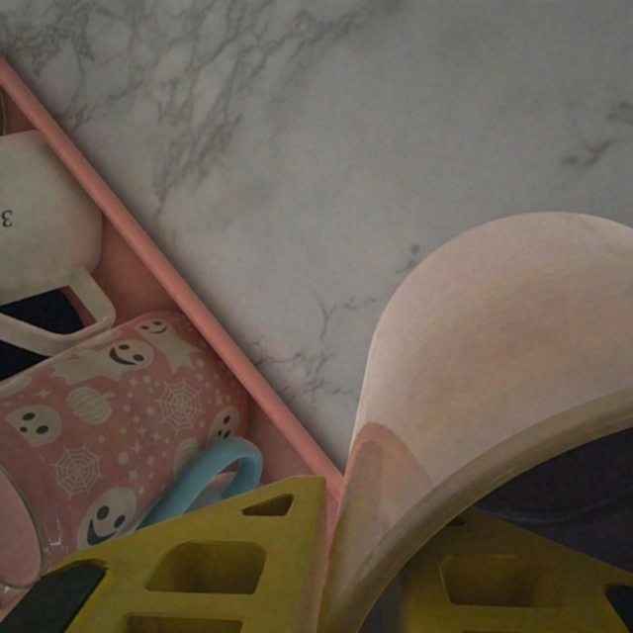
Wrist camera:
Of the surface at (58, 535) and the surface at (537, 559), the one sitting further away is the surface at (58, 535).
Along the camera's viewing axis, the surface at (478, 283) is 0.109m out.
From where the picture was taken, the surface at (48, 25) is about 0.325m away.
